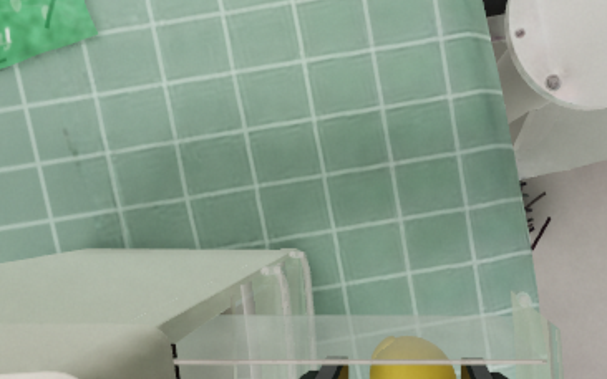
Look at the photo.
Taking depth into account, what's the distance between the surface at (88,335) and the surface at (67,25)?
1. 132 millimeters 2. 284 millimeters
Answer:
2
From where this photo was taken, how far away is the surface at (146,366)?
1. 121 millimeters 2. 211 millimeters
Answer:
1
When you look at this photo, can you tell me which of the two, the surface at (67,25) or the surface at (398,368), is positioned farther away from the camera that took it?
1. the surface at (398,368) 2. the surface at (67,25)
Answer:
2
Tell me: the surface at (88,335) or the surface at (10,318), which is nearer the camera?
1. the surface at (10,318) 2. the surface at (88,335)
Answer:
2
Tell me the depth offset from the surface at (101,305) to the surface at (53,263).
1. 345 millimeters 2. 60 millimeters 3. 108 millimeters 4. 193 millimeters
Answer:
3
